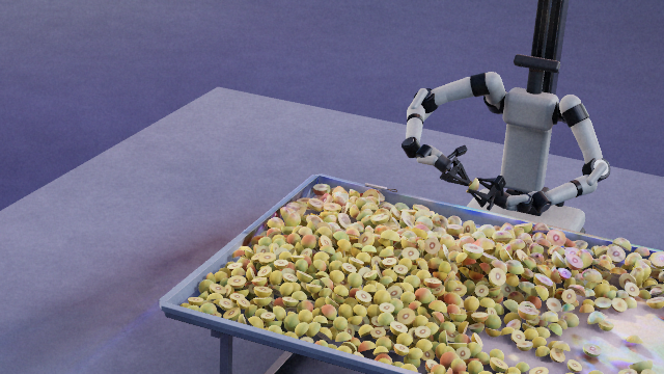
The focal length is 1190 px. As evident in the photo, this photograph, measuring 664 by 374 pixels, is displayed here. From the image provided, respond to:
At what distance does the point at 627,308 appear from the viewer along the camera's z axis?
3808mm

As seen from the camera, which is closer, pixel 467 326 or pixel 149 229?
pixel 467 326

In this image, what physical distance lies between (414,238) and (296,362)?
62.5 cm

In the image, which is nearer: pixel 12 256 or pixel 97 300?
pixel 97 300

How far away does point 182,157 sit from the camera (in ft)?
18.973

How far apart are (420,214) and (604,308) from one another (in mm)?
795

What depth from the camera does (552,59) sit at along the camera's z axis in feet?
15.310

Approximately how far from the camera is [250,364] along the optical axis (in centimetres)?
411.8

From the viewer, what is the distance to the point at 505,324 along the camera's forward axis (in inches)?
144.40

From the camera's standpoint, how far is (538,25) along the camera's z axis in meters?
4.640

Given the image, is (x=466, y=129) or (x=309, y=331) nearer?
(x=309, y=331)

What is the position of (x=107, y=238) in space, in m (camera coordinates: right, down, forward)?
(-0.931, 0.213, 4.940)

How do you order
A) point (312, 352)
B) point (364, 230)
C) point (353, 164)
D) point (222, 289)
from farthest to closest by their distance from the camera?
point (353, 164), point (364, 230), point (222, 289), point (312, 352)

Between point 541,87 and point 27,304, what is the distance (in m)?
2.119

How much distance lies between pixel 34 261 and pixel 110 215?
50.5cm

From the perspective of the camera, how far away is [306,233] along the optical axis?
3968 millimetres

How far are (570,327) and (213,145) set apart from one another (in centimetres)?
270.4

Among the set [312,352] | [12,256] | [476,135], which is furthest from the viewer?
[476,135]

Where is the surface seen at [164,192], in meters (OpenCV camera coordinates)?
(-0.758, 0.026, 5.392)

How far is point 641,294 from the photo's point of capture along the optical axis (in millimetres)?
3872

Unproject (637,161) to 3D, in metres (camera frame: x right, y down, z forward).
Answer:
(1.554, -0.129, 6.062)

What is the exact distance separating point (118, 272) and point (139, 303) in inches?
10.41

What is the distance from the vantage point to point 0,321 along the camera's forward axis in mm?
4287
